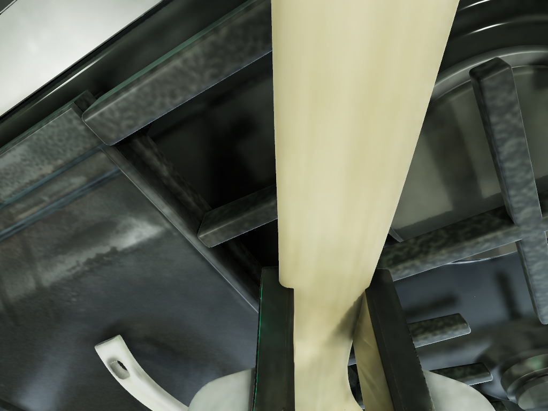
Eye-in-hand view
Pixel [48, 170] has a depth from the camera of 15.0 centimeters.
The segment joining the black stovetop grate at [146, 97] and the spoon at [151, 398] has a length of 18.2 centimeters.
Looking at the spoon at [151, 398] and the black stovetop grate at [146, 97], what sits nearer the lens is the black stovetop grate.
The distance from the camera to pixel [180, 362] is 24.2 centimeters.
